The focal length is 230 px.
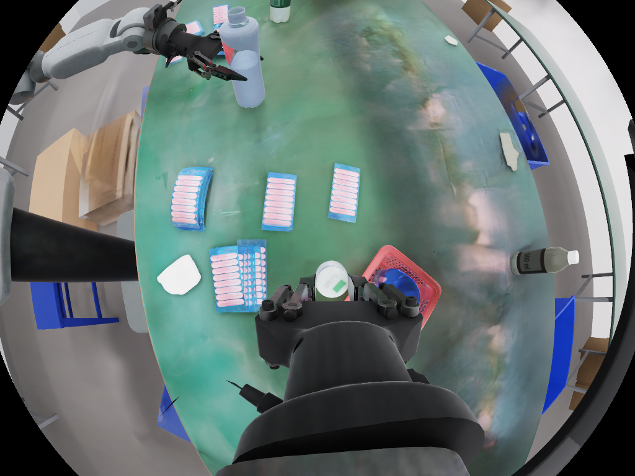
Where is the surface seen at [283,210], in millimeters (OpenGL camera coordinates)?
(-63, 51, -426)

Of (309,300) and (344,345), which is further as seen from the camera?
(309,300)

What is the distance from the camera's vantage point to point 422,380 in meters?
0.060

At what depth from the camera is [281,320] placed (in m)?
0.115

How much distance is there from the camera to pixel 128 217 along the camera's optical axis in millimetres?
826

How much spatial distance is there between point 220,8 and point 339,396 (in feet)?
3.141

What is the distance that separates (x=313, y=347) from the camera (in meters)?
0.078

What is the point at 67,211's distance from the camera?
73.1cm

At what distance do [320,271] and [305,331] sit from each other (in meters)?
0.119

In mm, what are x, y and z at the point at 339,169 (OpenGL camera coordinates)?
(44, 138, -453)

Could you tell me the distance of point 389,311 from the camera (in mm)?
112

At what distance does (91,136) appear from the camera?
2.782ft

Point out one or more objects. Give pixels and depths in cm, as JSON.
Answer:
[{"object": "translucent bottle", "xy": [238, 48], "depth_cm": 25.7}]

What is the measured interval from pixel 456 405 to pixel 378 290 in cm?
10.5

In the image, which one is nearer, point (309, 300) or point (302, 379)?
point (302, 379)

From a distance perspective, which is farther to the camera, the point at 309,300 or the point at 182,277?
the point at 182,277

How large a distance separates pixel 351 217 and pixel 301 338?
36.8cm

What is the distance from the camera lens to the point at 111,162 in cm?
86.7
